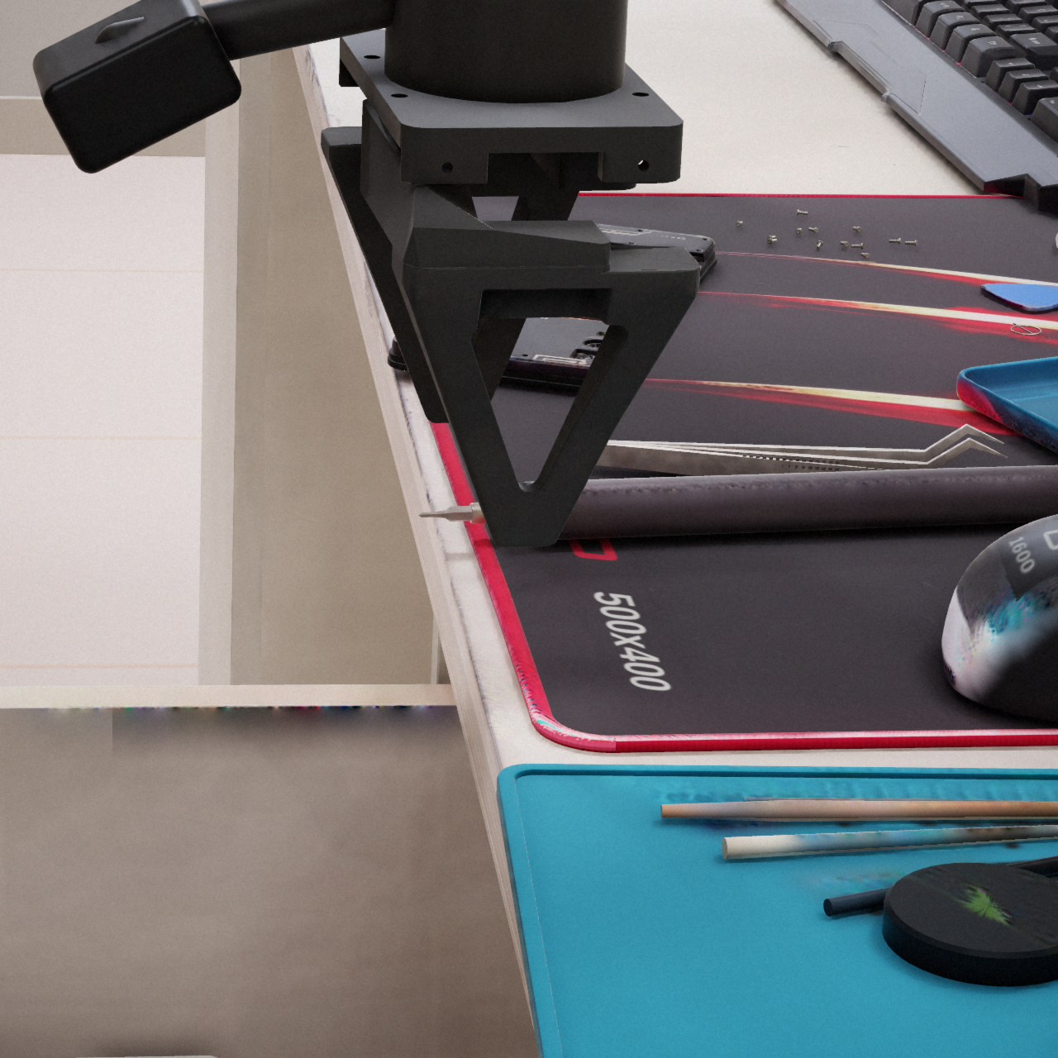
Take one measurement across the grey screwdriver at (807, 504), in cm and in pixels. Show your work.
Real span ≈ 1.6 cm
Edges: (806, 472), (808, 530)
Apparent span = √((808 − 806)² + (530 − 472)²) = 58 px
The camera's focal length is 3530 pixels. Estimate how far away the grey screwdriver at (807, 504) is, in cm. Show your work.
Distance = focal length × real span / apparent span = 3530 × 1.6 / 58 = 97.4 cm
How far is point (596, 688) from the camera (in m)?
0.869
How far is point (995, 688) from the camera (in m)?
0.862
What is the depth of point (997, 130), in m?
1.379
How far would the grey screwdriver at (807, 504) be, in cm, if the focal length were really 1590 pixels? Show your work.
Distance = focal length × real span / apparent span = 1590 × 1.6 / 58 = 43.9 cm
